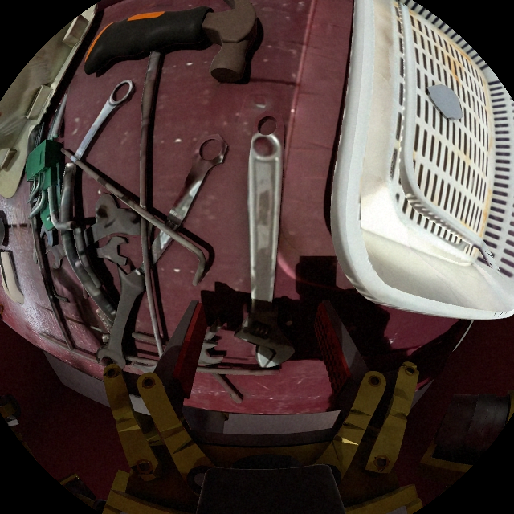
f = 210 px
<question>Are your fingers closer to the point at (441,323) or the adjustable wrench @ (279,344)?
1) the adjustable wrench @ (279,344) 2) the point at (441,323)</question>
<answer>1</answer>
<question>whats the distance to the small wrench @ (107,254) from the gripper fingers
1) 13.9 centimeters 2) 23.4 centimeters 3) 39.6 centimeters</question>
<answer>1</answer>
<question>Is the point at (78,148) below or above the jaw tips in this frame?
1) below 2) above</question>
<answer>2</answer>
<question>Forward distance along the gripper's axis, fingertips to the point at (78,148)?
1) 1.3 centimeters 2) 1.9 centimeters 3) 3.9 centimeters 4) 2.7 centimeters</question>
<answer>3</answer>
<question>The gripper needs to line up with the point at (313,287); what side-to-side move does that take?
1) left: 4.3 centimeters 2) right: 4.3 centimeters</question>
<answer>2</answer>
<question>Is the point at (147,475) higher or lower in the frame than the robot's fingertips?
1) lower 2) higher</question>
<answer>1</answer>
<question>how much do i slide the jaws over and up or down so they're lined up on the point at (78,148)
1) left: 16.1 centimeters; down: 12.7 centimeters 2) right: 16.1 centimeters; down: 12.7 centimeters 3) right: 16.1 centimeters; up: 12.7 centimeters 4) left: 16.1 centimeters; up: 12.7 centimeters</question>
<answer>4</answer>
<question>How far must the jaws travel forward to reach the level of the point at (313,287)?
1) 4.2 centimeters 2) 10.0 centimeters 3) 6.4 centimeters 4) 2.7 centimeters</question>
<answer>4</answer>
